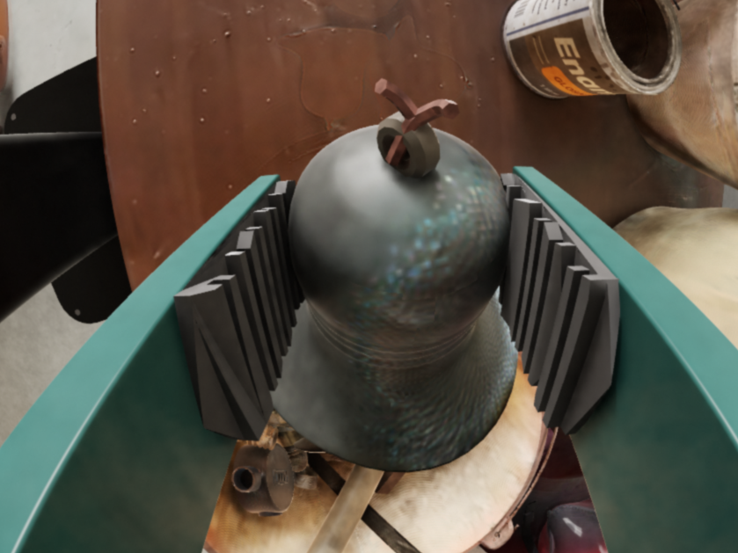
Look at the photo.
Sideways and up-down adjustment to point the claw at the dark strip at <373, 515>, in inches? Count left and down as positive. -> [+0.5, +11.6]
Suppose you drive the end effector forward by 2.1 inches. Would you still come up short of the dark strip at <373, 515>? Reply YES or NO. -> YES
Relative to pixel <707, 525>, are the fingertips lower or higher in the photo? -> higher
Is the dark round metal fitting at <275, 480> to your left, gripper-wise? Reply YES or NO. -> YES
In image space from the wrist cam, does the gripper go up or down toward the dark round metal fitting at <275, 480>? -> down
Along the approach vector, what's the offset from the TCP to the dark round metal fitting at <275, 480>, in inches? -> 3.5
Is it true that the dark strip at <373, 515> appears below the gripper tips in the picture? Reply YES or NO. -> YES
